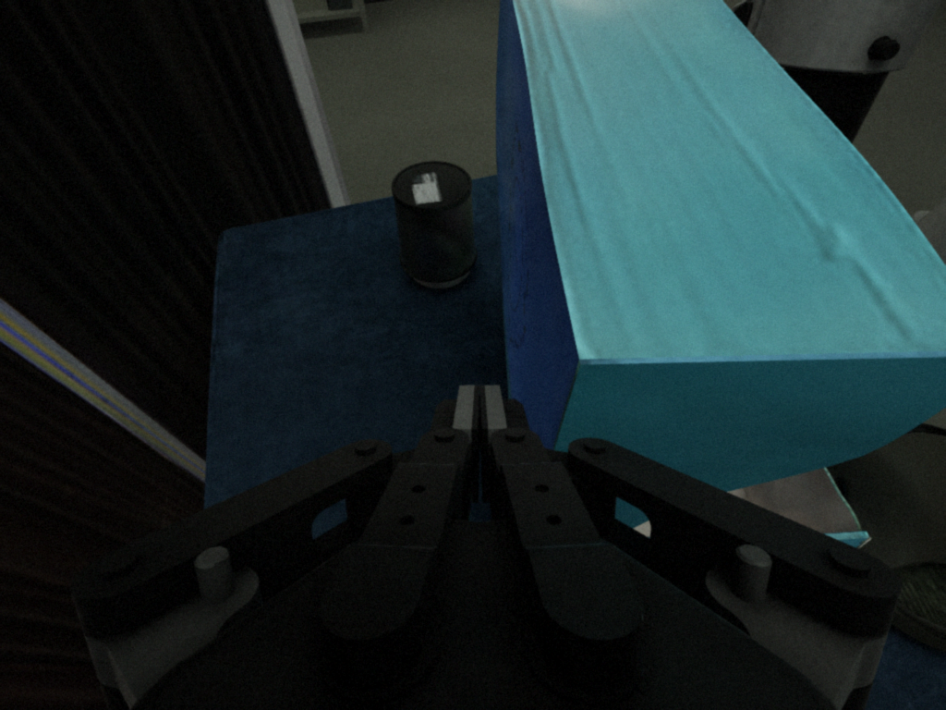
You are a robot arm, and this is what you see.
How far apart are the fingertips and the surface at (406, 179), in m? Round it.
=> around 0.37 m
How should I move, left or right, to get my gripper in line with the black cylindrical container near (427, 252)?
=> left
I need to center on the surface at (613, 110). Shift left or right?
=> right
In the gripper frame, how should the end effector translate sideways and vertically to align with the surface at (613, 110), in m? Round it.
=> 0.04 m to the right, 0.10 m up
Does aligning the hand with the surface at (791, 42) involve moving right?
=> yes
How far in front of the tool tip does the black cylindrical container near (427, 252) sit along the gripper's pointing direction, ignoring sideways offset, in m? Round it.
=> around 0.34 m
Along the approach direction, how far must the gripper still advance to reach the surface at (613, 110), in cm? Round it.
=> around 3 cm
